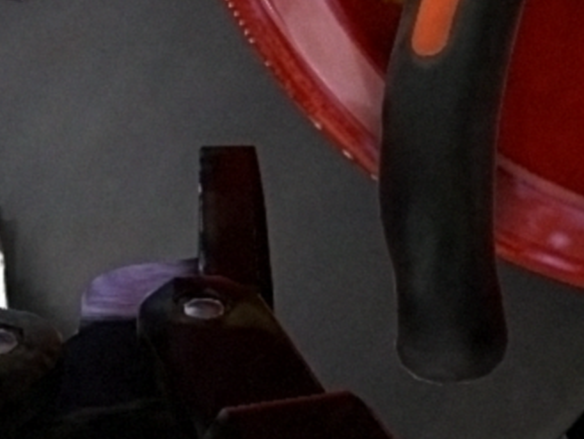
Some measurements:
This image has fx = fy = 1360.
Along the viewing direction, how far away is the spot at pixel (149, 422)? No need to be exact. 12 centimeters
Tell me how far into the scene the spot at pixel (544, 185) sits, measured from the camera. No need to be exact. 19 centimeters
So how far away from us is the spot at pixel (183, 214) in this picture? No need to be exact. 25 centimeters
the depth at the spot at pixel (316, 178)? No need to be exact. 25 centimeters
